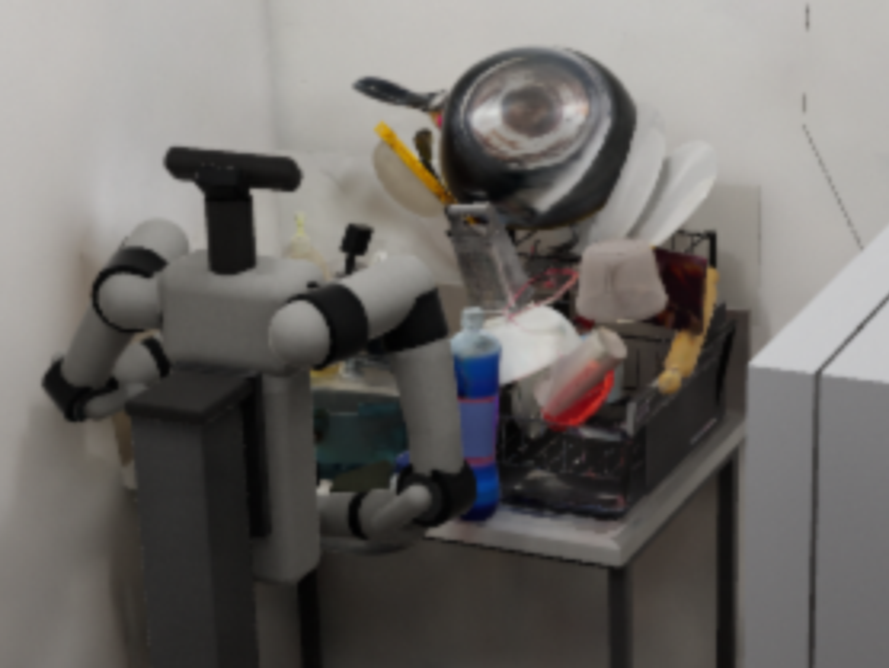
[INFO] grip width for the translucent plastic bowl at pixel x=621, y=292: 11 cm.
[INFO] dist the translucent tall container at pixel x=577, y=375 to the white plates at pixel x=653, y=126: 38 cm.
